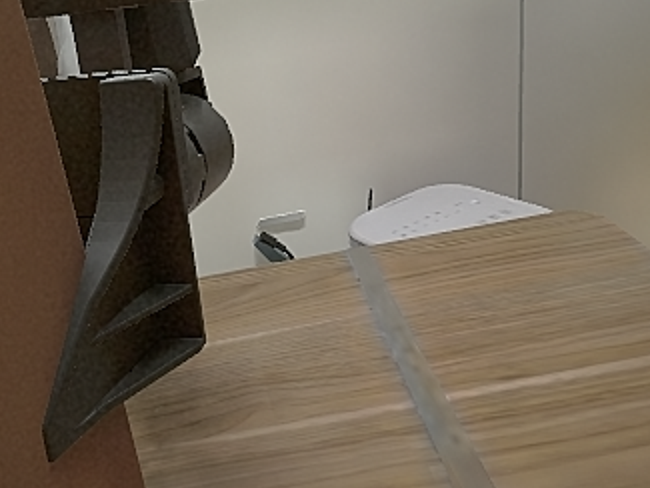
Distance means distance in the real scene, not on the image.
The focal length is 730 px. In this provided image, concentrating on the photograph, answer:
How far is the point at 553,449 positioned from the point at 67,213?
307 millimetres

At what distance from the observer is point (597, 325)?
1.684 feet

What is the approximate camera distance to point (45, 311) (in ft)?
0.660

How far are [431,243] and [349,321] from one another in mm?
135

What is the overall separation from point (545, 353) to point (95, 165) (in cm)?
33.8

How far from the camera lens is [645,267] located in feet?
1.883

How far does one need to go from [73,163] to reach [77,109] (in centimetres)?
2.0

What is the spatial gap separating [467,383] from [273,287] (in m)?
0.195

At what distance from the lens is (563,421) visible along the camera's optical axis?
17.03 inches

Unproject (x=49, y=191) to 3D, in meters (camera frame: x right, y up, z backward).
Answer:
(-0.080, 0.015, -0.204)

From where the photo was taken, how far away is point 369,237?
1301 millimetres

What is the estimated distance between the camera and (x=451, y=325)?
0.530 meters

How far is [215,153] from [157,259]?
9.9cm

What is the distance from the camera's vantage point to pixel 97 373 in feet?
0.738

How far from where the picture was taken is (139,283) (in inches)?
9.96

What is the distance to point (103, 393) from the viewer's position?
0.750ft

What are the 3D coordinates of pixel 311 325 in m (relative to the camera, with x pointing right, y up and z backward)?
(-0.012, -0.060, -0.547)

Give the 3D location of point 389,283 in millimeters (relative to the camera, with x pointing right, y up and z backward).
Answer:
(49, -31, -591)
